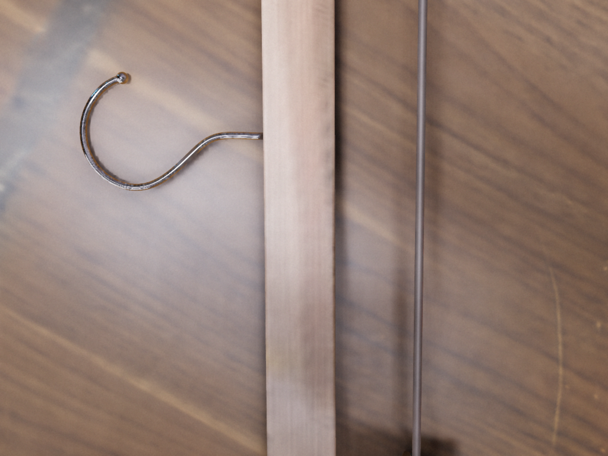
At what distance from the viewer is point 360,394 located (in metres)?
0.250

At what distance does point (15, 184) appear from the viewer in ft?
0.796

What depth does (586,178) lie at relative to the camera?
24.2 cm

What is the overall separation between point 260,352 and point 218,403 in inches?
1.12

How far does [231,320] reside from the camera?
0.247 meters

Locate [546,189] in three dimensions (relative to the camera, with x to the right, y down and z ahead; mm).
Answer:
(99, -16, 243)

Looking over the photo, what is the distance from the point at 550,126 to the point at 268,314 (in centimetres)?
13.6

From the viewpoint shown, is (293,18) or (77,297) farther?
(77,297)

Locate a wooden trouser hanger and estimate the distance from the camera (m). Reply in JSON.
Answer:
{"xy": [291, 137], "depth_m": 0.227}

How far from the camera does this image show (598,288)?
246 millimetres

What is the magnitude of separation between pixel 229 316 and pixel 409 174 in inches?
3.72

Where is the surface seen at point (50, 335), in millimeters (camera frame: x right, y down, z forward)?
(-106, 45, 248)

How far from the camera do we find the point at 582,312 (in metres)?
0.247

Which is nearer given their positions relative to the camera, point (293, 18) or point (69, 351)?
point (293, 18)

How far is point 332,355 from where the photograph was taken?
23.4 cm

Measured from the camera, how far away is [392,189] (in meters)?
0.243

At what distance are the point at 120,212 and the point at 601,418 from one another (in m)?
0.219
